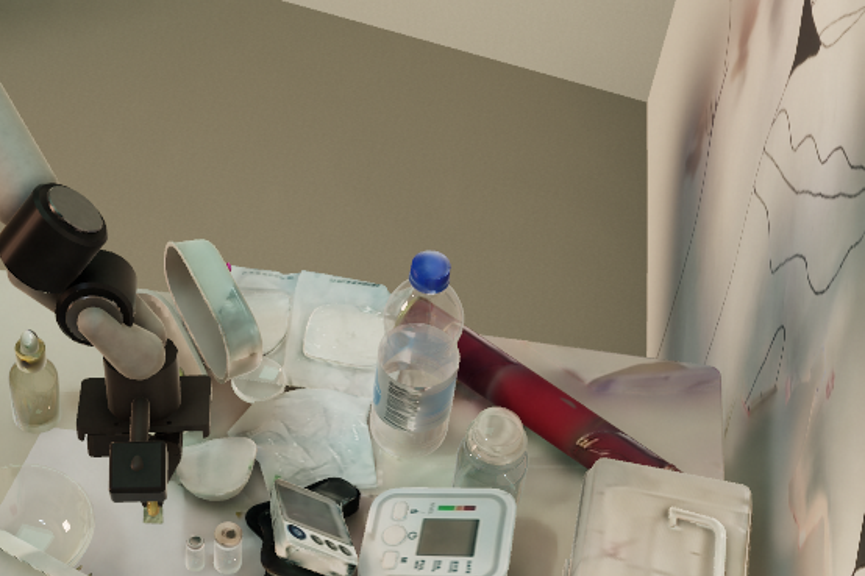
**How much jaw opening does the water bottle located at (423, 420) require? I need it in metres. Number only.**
0.07

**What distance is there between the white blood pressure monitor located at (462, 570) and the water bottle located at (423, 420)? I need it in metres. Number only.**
0.15

